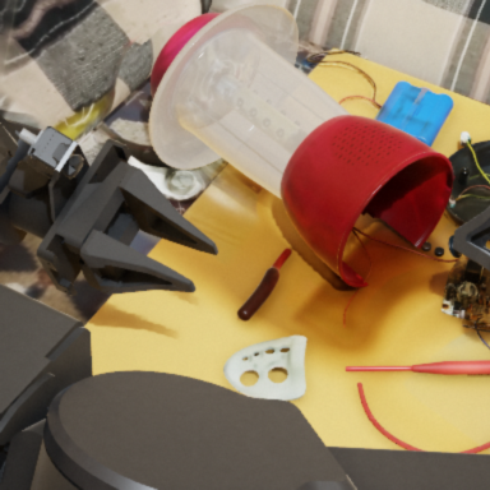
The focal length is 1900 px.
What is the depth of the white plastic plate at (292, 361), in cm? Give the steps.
True size: about 6.1 cm
Edge pixels: (223, 366), (304, 368)
Size in pixels = sqrt((304 - 223)^2 + (368 - 366)^2) = 81 px
Depth = focal length * true size / size in pixels = 1900 * 6.1 / 81 = 143.1 cm
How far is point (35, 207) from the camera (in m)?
1.344
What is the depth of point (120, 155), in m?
1.357
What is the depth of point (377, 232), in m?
1.537
